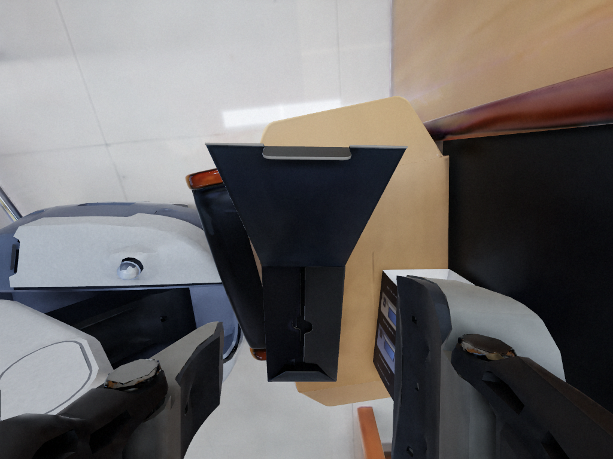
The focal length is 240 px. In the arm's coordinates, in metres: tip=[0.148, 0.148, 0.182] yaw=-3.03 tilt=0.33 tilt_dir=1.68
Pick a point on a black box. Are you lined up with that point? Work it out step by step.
Black box: at (303, 226)
Spot straight below the gripper: (306, 237)
Gap right in the image ≈ -0.003 m
Gap up in the image ≈ 0.013 m
Image right, in the arm's axes = (cos(yaw), sin(yaw)) = (cos(-3.03), sin(-3.03)) = (-0.994, -0.111)
Image up, in the arm's axes = (-sin(yaw), cos(yaw)) = (0.111, -0.994)
Move = gap right × image right + gap up × image up = -0.003 × (-0.994, -0.111) + 0.013 × (0.111, -0.994) = (0.004, -0.013) m
Goal = tip + move = (0.148, 0.148) + (0.004, -0.013) = (0.152, 0.135) m
Length of the move = √(0.004² + (-0.013)²) = 0.014 m
Lined up (within 0.02 m)? 0.014 < 0.02, so yes
